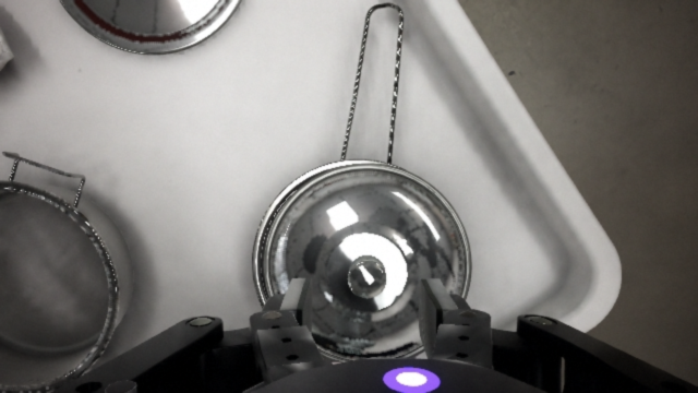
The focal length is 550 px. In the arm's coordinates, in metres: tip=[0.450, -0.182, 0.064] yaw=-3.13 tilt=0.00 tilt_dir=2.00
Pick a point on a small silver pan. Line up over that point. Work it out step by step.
Small silver pan: pixel (257, 264)
Where the gripper would land: (363, 277)
Gap right in the image ≈ -0.048 m
Gap up in the image ≈ -0.001 m
Image right, in the arm's axes = (cos(yaw), sin(yaw)) = (cos(-3.13), sin(-3.13)) = (-1.000, -0.012)
Image up, in the arm's axes = (-sin(yaw), cos(yaw)) = (0.012, -1.000)
Move = gap right × image right + gap up × image up = -0.048 × (-1.000, -0.012) + (-0.001) × (0.012, -1.000) = (0.048, 0.002) m
Goal = tip + move = (0.450, -0.182) + (0.048, 0.002) = (0.498, -0.180) m
Length of the move = √(0.048² + 0.002²) = 0.048 m
Already lined up (within 0.02 m)? 0.048 ≥ 0.02, so no
